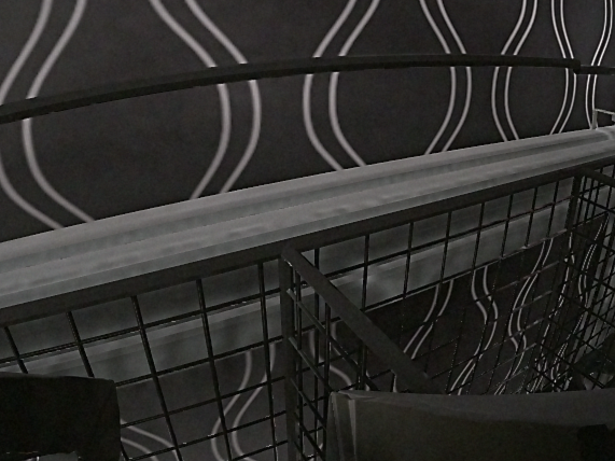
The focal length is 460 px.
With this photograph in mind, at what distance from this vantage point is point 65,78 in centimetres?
9.0

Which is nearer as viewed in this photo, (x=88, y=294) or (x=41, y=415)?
(x=41, y=415)

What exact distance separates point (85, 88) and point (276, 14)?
0.193ft

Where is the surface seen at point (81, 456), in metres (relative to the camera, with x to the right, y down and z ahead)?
(-0.033, 0.033, 0.055)

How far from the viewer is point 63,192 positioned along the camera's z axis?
100mm

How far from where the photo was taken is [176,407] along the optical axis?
0.141 m

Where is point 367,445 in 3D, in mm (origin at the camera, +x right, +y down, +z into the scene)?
(6, 20, 40)

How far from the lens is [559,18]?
0.167 metres

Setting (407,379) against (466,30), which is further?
(466,30)

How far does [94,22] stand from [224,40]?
0.107 ft

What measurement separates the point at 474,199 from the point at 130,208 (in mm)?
88

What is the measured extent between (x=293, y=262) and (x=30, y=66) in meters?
0.073

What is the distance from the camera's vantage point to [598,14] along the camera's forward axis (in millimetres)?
183

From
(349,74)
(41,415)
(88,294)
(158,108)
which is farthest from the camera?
(349,74)

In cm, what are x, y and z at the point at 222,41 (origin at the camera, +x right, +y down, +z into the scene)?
(-2.1, -4.7, 10.5)

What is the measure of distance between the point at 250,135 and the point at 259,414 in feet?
0.336

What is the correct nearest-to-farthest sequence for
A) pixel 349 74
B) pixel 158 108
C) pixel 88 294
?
1. pixel 88 294
2. pixel 158 108
3. pixel 349 74

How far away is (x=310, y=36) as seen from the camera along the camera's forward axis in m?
0.116

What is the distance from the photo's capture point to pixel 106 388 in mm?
66

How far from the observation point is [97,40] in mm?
91

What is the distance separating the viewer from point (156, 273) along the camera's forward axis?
81 millimetres
